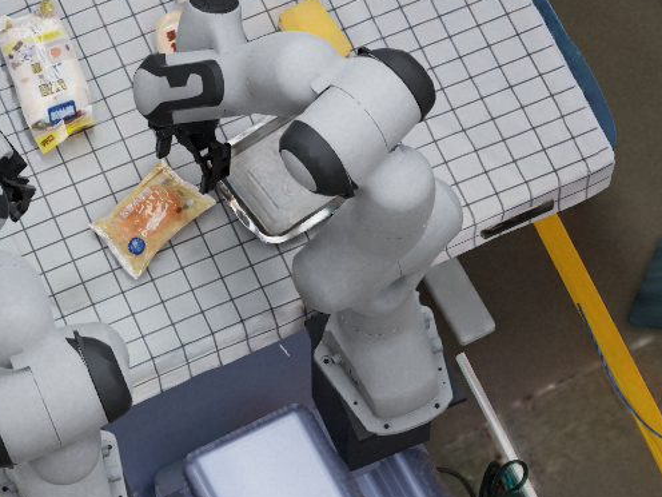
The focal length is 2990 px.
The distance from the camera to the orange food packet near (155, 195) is four hundred forty-four centimetres.
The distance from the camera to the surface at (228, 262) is four hundred forty-three centimetres.
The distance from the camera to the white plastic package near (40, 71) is four hundred forty-nine centimetres.
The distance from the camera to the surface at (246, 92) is three hundred eighty-nine centimetres.
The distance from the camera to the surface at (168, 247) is four hundred forty-four centimetres.
